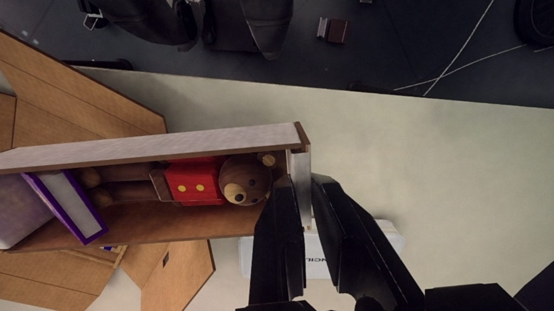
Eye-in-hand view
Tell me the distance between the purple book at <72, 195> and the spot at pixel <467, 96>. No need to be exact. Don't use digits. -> One hundred forty-seven centimetres
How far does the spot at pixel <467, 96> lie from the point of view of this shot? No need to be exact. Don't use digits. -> Ninety-nine centimetres
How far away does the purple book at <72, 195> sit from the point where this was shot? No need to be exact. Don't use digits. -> Nine centimetres
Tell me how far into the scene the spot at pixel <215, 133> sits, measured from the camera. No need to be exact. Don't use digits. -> Ten centimetres
